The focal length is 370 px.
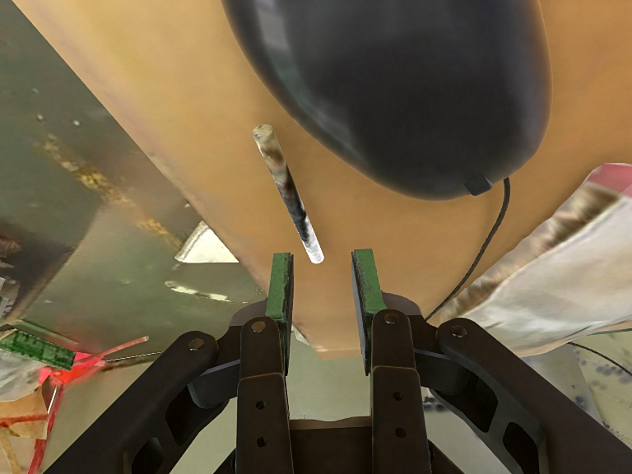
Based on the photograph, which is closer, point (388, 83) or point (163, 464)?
point (388, 83)

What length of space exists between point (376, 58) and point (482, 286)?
180mm

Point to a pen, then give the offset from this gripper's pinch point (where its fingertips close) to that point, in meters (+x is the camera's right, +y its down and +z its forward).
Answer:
(303, 225), offset (-0.009, -0.021, 0.002)

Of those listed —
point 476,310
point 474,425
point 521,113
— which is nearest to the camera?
point 521,113

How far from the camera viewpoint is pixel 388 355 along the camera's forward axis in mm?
104

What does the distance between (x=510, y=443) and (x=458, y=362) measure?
0.02 meters

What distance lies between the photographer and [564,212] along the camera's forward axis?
161mm

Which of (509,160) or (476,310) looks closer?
(509,160)

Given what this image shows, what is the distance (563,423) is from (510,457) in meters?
0.02

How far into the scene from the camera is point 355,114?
0.255ft

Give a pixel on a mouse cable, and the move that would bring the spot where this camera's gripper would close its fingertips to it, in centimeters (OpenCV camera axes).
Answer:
(501, 217), offset (7.9, -2.4, 0.3)

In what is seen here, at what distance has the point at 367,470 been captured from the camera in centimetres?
8.1

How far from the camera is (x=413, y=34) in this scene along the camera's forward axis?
64 millimetres

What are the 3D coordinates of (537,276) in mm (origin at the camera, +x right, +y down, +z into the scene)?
(110, 19, 184)

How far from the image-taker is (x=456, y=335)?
108 mm

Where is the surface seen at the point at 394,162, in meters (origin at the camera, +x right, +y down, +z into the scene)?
(0.020, -0.019, 0.093)

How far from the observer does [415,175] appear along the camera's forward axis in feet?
0.33

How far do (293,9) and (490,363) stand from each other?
0.10 meters

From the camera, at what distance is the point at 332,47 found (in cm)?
6.6
